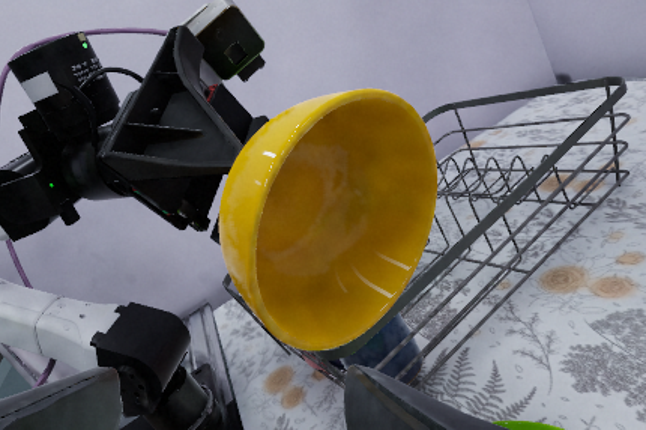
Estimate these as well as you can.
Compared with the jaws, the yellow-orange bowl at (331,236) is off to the right.
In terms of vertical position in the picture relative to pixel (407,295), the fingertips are further down.
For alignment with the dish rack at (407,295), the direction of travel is right.
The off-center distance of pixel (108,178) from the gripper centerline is 100 mm to the left.
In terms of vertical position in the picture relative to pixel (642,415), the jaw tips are further up.
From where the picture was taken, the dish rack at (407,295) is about 351 mm away.
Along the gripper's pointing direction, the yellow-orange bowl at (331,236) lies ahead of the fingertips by 139 mm.
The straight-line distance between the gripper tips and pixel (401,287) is 154 mm.
